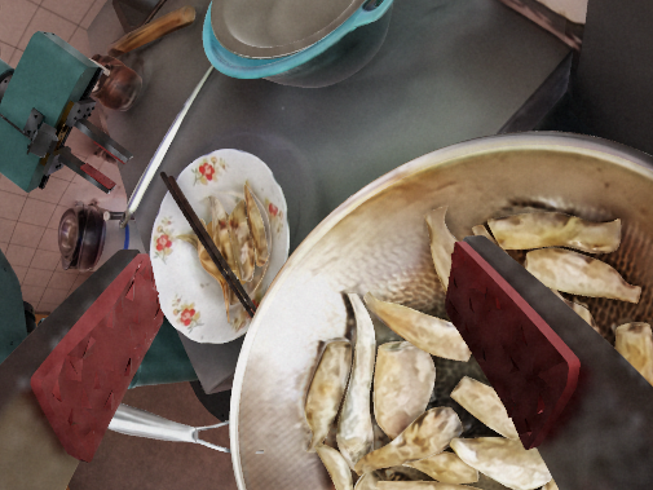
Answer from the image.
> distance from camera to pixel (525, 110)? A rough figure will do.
~28 centimetres.
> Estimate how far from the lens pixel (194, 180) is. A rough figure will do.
~39 centimetres.
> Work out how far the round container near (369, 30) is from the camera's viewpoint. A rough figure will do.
~27 centimetres.
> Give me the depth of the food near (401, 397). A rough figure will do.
~25 centimetres.
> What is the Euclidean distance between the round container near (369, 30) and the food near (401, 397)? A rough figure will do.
~30 centimetres.
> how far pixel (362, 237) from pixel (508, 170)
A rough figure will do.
~10 centimetres.
